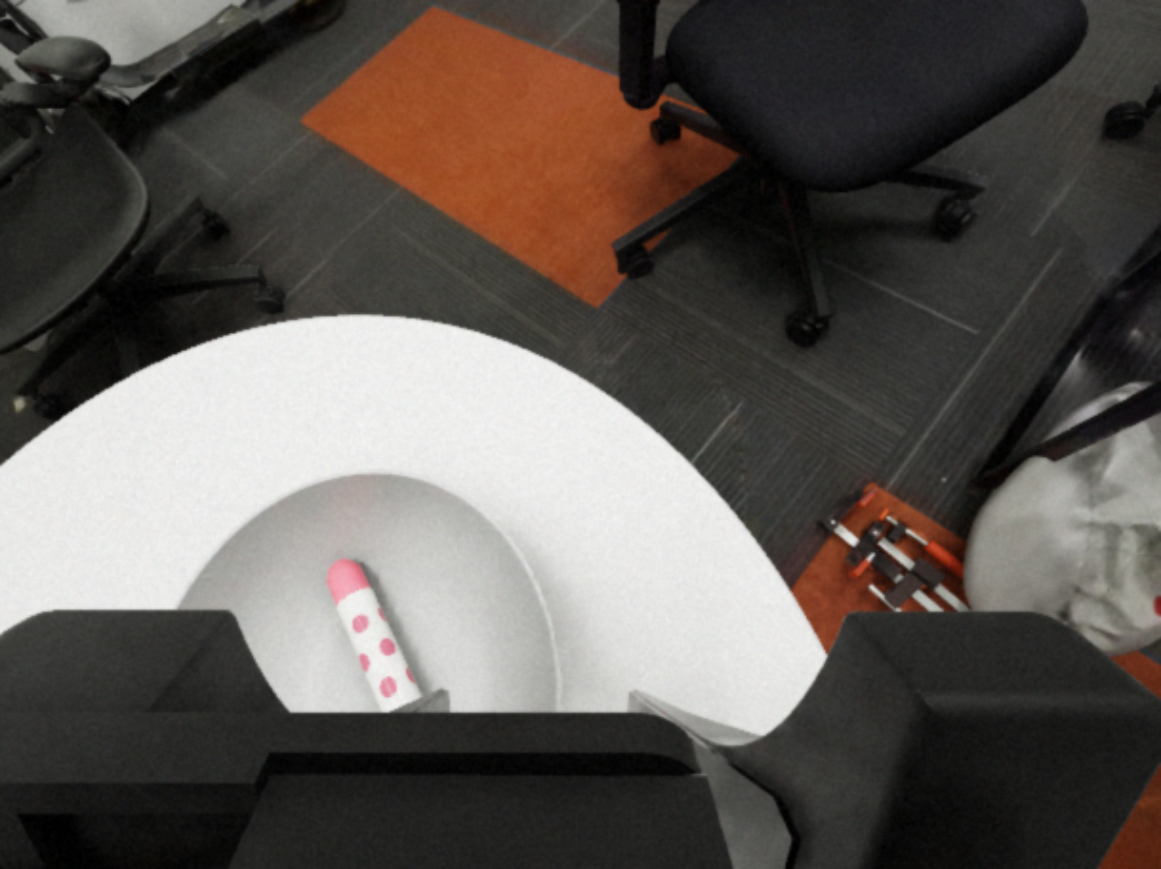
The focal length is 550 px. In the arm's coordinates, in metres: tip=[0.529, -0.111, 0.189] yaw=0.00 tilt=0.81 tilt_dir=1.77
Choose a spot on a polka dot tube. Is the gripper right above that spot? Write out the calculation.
Polka dot tube: pixel (393, 673)
Where the gripper would land: (589, 680)
Gap right in the picture ≈ -0.083 m
Gap up in the picture ≈ 0.003 m
Picture right, in the arm's axes = (cos(yaw), sin(yaw)) = (cos(0.00), sin(0.00)) = (1.000, 0.000)
Picture up, in the arm's axes = (-sin(yaw), cos(yaw)) = (0.000, 1.000)
Move = gap right × picture right + gap up × picture up = -0.083 × (1.000, 0.000) + 0.003 × (0.000, 1.000) = (-0.083, 0.003) m
Target = tip + move = (0.529, -0.111) + (-0.083, 0.003) = (0.446, -0.108) m
Distance to move = √((-0.083)² + 0.003²) = 0.083 m
Lined up (within 0.02 m)? 0.083 ≥ 0.02, so no
